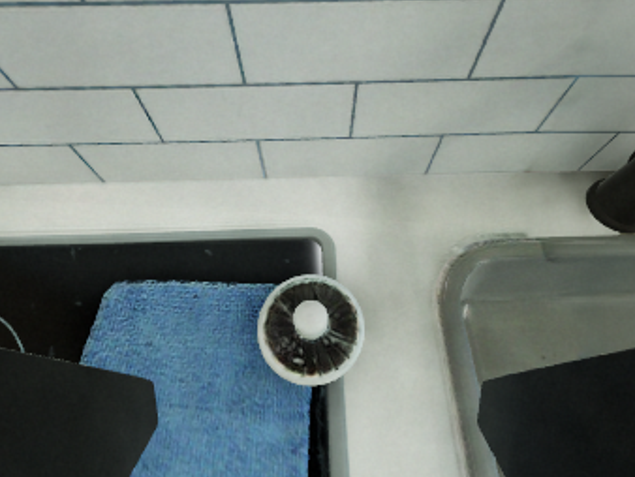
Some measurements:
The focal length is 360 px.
forward reach from the jaw tips to the spot at (151,246): 12.0 centimetres
pre-approach TCP alignment for the spot at (77,68): 10.0 centimetres left / 8.4 centimetres up
the spot at (570,248) left/right of gripper: Right
the spot at (151,246) offset left or right of the gripper: 9.2 centimetres left
